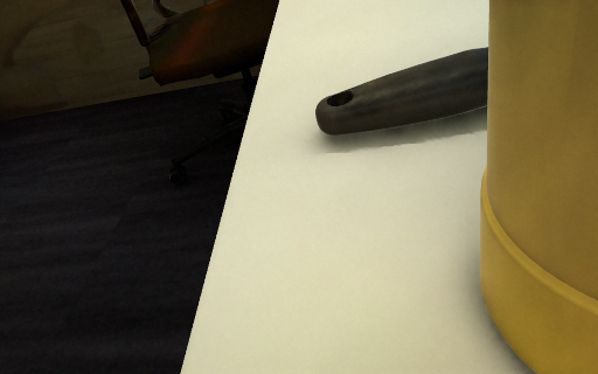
Is it the chair near (209, 44) or the point at (589, 74) that's closer to the camera? The point at (589, 74) is nearer.
distance from camera to the point at (228, 60)? 114.7 centimeters.
Quick one: depth of the point at (187, 201)? The point at (187, 201) sits about 152.7 centimeters away.
